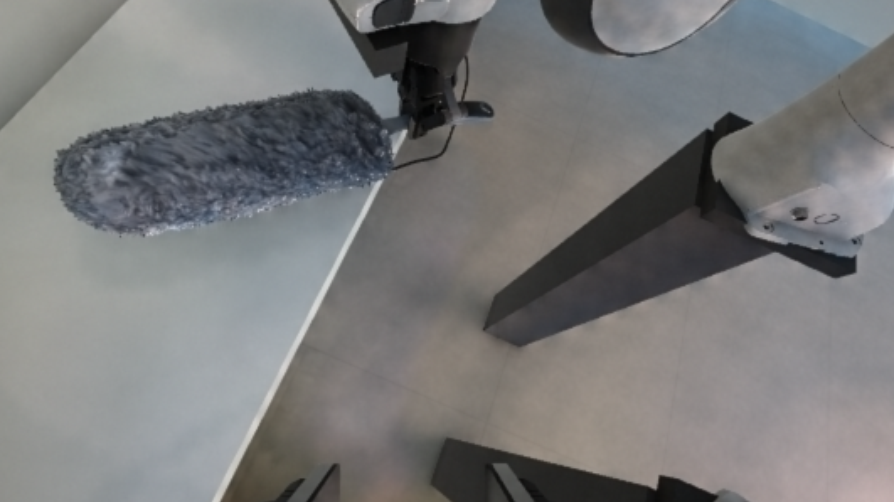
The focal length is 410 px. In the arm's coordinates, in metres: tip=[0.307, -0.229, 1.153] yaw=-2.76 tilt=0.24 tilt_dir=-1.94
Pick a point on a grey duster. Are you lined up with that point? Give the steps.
Grey duster: pixel (305, 140)
Where the gripper would land: (353, 421)
Gap right in the picture ≈ -0.073 m
Gap up in the picture ≈ 0.270 m
Picture right, in the arm's axes = (cos(yaw), sin(yaw)) = (cos(-2.76), sin(-2.76)) = (-0.928, -0.372)
Picture up, in the arm's axes = (-sin(yaw), cos(yaw)) = (0.372, -0.928)
Move = gap right × picture right + gap up × picture up = -0.073 × (-0.928, -0.372) + 0.270 × (0.372, -0.928) = (0.168, -0.223) m
New position = tip + move = (0.307, -0.229) + (0.168, -0.223) = (0.475, -0.452) m
Length of the move = √(0.168² + (-0.223)²) = 0.279 m
Lined up (within 0.02 m)? 0.279 ≥ 0.02, so no
